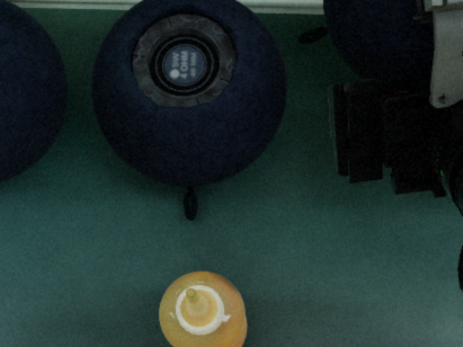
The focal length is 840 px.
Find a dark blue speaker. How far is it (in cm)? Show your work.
Pixel: (157, 67)
Edge pixels: (119, 17), (259, 157)
Span in pixels = sqrt((259 - 119)^2 + (157 - 17)^2) = 198 px
Real span: about 12.6 cm
Depth = focal length * real span / span in pixels = 840 * 12.6 / 198 = 53.5 cm
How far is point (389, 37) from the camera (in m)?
0.49
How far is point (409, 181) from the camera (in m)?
0.48
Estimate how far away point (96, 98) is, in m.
0.54
